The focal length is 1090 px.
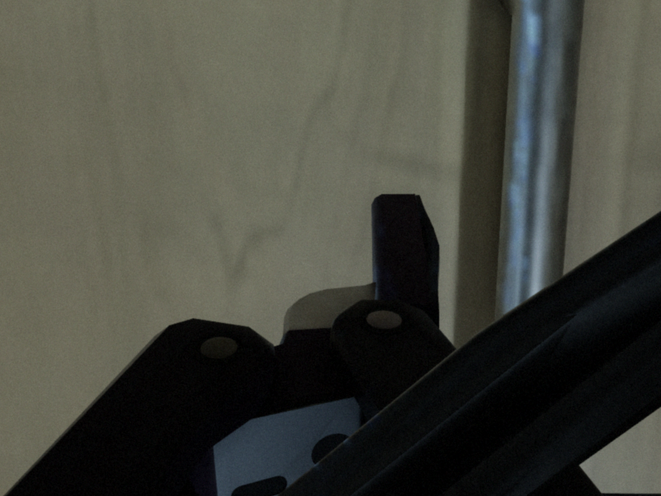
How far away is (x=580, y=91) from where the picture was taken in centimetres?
21.8

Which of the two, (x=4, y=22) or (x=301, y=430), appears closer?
(x=301, y=430)

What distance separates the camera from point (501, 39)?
215 millimetres

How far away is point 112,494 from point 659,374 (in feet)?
0.20

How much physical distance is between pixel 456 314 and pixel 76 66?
0.09 m

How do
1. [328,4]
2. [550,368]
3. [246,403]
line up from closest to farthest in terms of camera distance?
[550,368] < [246,403] < [328,4]

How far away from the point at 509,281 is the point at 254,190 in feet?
0.19

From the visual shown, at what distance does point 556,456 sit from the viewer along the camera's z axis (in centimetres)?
4.6

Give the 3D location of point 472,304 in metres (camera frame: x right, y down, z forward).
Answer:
(0.030, 0.012, 0.232)

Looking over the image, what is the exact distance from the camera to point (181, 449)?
0.10 metres

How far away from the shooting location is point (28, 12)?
214 mm

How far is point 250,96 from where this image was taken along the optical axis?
8.62 inches

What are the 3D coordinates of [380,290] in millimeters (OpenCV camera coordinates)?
(6, 5, 136)

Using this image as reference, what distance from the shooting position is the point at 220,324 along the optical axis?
0.12 m

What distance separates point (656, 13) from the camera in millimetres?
213

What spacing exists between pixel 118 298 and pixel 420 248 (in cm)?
10.6

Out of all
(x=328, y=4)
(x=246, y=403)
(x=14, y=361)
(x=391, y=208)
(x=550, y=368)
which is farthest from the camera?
(x=14, y=361)

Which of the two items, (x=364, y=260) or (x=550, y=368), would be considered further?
(x=364, y=260)

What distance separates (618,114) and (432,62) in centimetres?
3.9

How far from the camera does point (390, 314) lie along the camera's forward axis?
0.401ft

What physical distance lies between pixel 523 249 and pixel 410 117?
40mm

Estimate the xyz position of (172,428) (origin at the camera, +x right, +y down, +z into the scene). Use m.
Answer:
(-0.015, 0.017, 0.104)

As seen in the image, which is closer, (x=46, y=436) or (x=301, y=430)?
(x=301, y=430)
